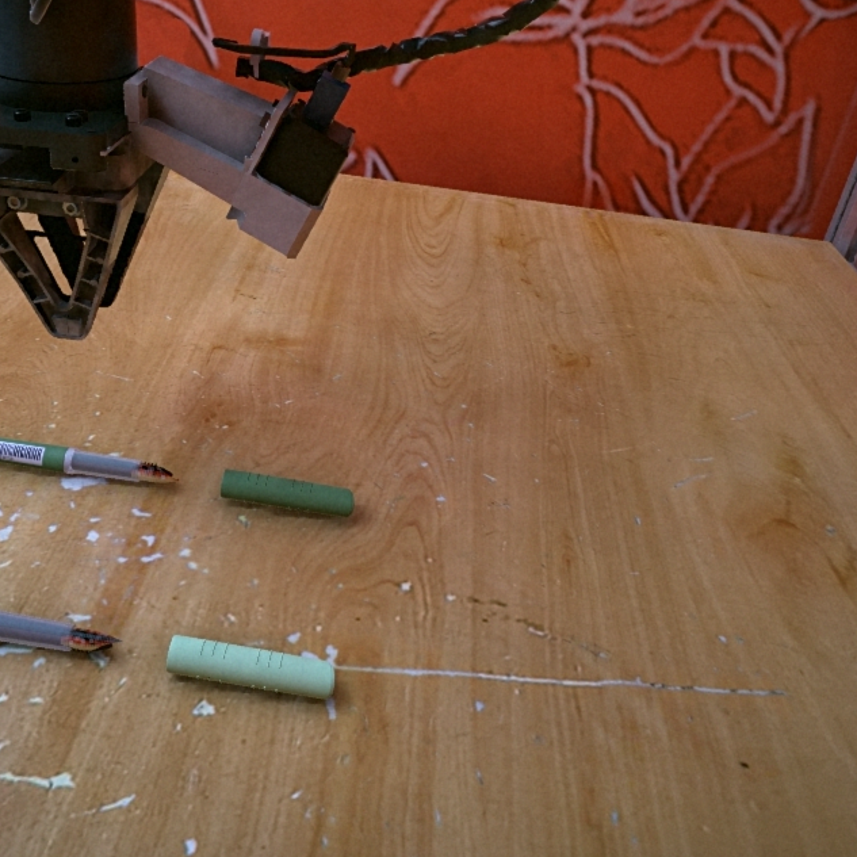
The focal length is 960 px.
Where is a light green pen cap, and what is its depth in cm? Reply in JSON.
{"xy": [316, 683], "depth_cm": 32.7}
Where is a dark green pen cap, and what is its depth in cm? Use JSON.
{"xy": [249, 489], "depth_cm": 41.5}
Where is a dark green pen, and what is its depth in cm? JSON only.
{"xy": [81, 463], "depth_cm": 42.1}
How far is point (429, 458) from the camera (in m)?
0.470
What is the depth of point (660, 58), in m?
0.799
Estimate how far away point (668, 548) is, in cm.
42.8
